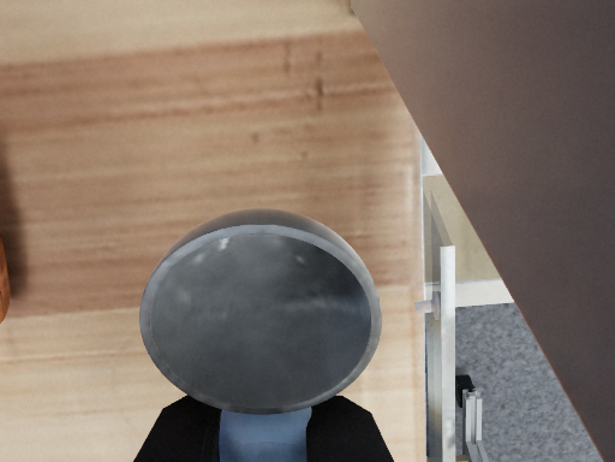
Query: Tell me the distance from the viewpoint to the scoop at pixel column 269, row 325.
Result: 12.0 cm
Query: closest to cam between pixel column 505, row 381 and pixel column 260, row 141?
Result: pixel column 260, row 141
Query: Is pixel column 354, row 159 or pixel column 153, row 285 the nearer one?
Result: pixel column 153, row 285
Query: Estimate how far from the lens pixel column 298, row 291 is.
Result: 11.8 cm
